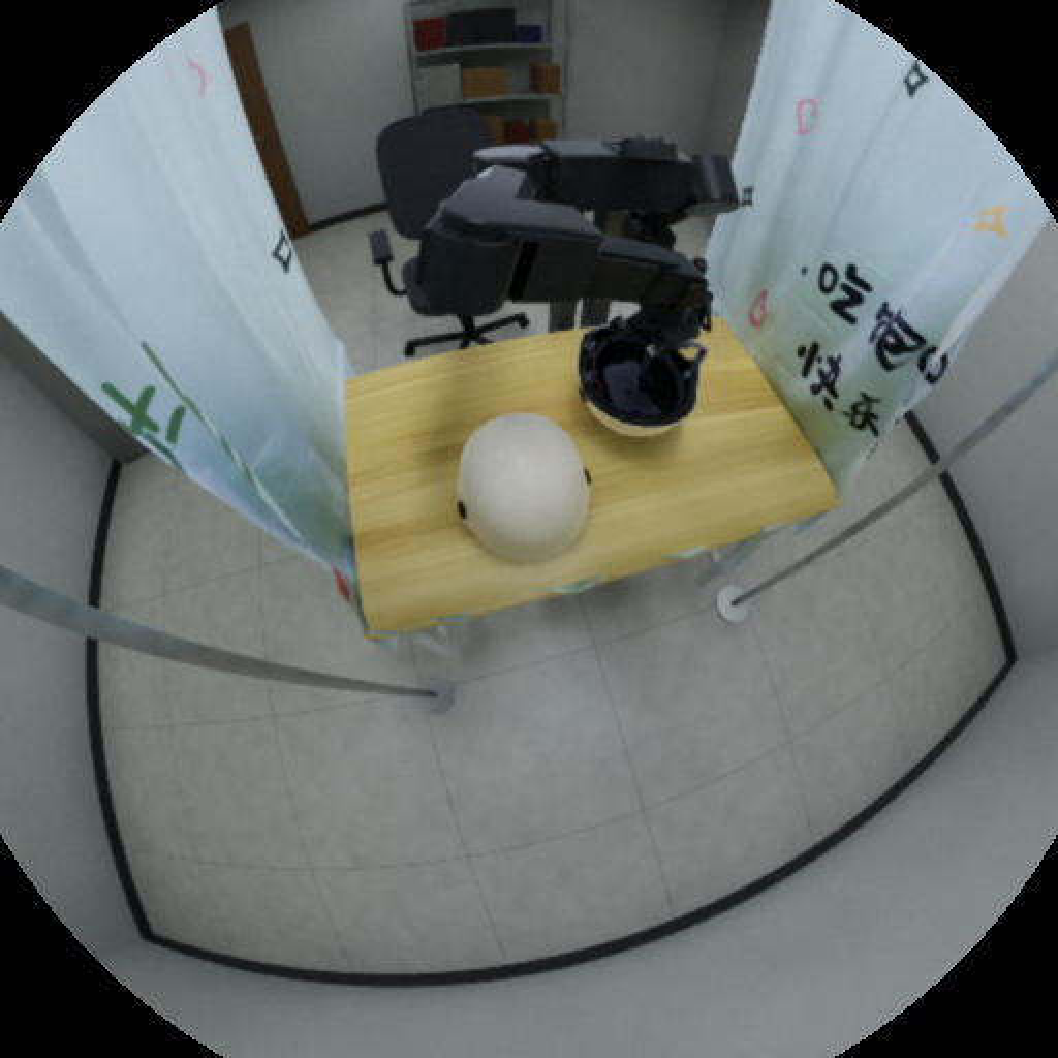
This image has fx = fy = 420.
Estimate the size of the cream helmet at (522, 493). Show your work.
Actual size ~ 23.8 cm
Edges: (515, 559), (531, 413)
Apparent size = sqrt((531 - 515)**2 + (559 - 413)**2) = 147 px
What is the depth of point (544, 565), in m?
0.704
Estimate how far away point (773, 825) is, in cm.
107.6
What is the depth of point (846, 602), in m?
1.406
